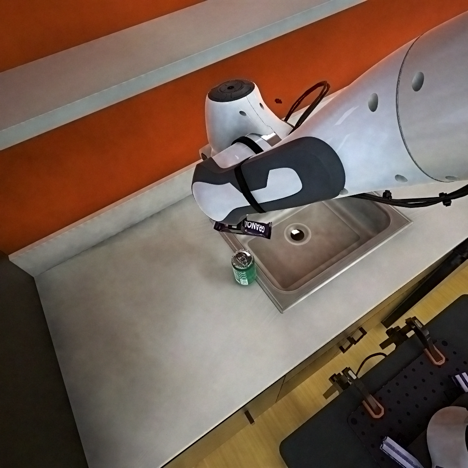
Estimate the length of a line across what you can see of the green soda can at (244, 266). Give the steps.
True span ≈ 5.5 cm
Edges: (233, 269), (255, 264)
Span in the image = √((255 - 233)² + (269 - 264)²) = 23 px
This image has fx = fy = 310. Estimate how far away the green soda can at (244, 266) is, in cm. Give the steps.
Depth = focal length × true span / span in the image = 310 × 5.5 / 23 = 74.1 cm
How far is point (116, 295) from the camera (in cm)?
84.3
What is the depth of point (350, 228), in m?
1.033
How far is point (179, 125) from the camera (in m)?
0.834
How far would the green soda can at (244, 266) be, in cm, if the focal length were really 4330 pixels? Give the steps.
Depth = focal length × true span / span in the image = 4330 × 5.5 / 23 = 1035.4 cm
